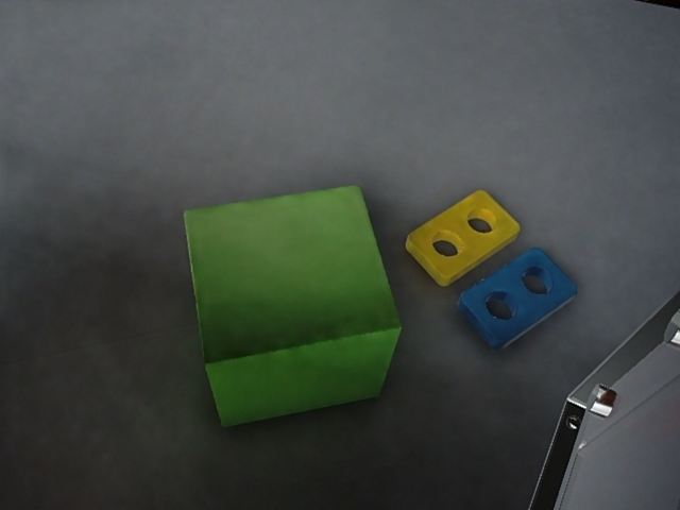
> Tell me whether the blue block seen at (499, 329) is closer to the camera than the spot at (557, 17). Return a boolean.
true
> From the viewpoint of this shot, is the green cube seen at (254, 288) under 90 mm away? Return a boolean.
false
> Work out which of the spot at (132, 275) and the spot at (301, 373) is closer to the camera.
It looks like the spot at (301, 373) is nearer.
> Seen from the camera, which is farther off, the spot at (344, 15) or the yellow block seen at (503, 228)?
The spot at (344, 15) is farther.
